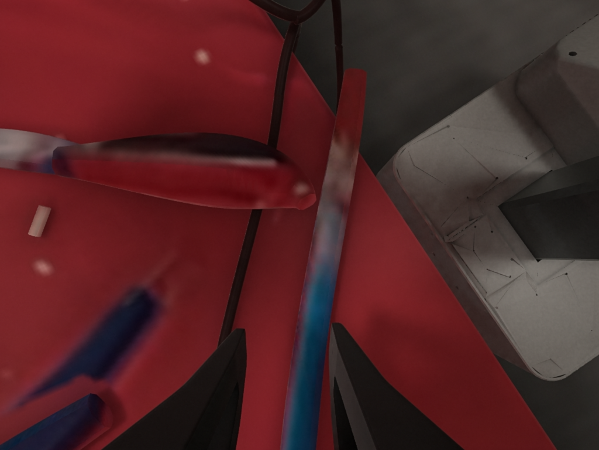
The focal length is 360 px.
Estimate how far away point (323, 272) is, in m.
0.145
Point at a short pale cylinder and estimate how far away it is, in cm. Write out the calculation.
Pixel: (37, 221)
Endpoints: (34, 236), (45, 206)
Span in the image = sqrt((45 - 34)**2 + (236 - 206)**2) = 32 px
Real span ~ 1.3 cm
Depth = focal length * real span / span in the image = 360 * 1.3 / 32 = 14.6 cm
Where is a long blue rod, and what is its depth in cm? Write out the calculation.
Pixel: (310, 347)
Endpoints: (308, 257), (339, 262)
Span in the image = sqrt((339 - 308)**2 + (262 - 257)**2) = 31 px
Real span ~ 1.3 cm
Depth = focal length * real span / span in the image = 360 * 1.3 / 31 = 15.1 cm
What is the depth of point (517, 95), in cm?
66.8
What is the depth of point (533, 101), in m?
0.641
